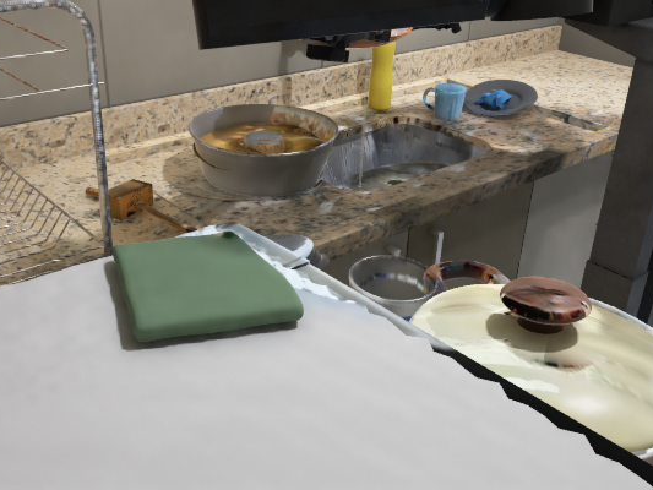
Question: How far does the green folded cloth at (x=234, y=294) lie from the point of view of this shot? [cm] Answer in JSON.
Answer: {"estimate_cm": 51.3}

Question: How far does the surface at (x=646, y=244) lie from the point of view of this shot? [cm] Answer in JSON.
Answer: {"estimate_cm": 105.1}

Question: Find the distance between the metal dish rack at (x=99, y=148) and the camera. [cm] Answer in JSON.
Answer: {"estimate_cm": 91.0}

